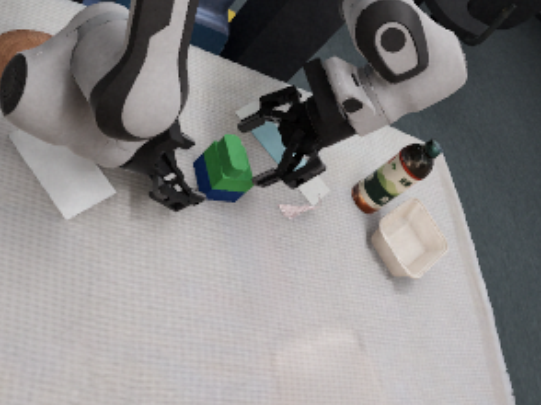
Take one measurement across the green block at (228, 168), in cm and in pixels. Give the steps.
True size ≈ 8.2 cm
Edges: (221, 138), (234, 191)
Size in pixels = √((234 − 221)² + (191 − 138)²) = 55 px
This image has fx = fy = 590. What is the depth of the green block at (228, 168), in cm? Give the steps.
Distance from the camera = focal length × true size / size in pixels = 590 × 8.2 / 55 = 88.0 cm
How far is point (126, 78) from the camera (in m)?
0.55
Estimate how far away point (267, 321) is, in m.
0.82
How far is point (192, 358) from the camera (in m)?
0.73
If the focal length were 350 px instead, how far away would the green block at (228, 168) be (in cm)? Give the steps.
Distance from the camera = focal length × true size / size in pixels = 350 × 8.2 / 55 = 52.2 cm
